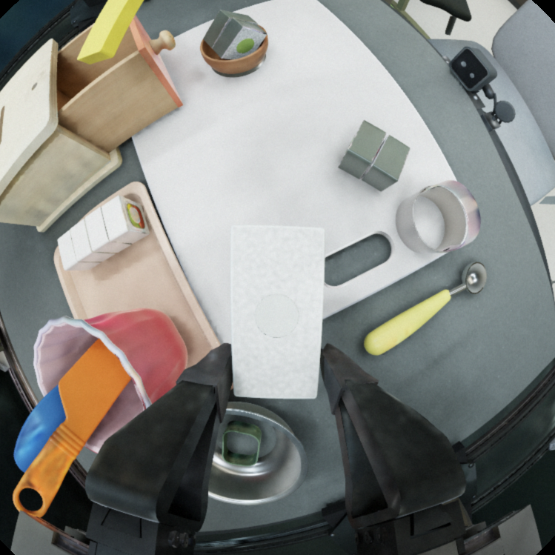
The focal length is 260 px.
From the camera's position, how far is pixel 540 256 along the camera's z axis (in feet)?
0.68

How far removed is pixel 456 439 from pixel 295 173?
13.99 inches

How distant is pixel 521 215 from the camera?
0.680 ft

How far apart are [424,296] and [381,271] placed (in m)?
0.06

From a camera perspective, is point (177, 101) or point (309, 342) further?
point (177, 101)

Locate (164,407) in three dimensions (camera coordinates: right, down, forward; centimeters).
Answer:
(-3.6, 4.1, 7.0)

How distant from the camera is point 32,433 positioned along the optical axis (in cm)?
9.1

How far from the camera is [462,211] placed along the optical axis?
0.17 metres

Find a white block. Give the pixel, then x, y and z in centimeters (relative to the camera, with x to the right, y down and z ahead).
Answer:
(82, 253), at (-17.2, -2.2, 18.6)

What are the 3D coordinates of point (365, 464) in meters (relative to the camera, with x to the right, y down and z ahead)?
(0.032, 0.068, 0.074)

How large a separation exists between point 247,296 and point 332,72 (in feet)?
0.81

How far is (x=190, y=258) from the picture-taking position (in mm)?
219

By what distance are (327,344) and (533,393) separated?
37.6cm

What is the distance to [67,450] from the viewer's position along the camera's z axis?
0.10 metres

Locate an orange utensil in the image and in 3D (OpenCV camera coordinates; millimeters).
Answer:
[79,391], at (-135, 78, 130)

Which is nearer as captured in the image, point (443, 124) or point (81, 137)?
point (81, 137)

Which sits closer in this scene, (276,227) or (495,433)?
(276,227)

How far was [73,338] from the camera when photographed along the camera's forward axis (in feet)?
0.50

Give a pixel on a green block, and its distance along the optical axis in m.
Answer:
(389,157), 0.169 m

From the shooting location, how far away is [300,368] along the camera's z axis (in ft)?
0.33

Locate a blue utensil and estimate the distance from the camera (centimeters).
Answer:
(44,427), 10.0 centimeters
